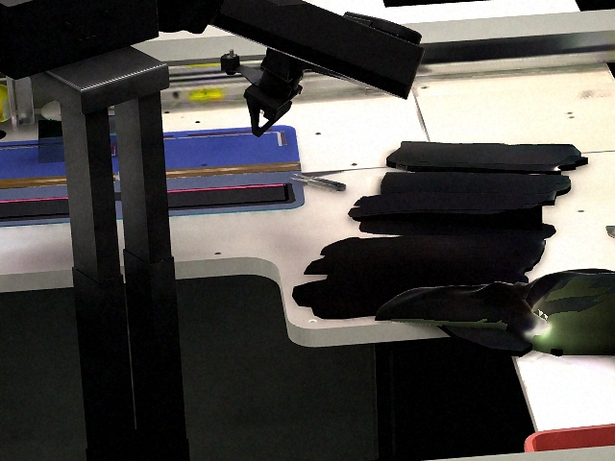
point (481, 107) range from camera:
4.99 metres
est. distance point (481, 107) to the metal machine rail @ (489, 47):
0.16 metres
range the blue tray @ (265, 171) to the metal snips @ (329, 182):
0.13 metres
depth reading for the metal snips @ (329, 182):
4.70 metres
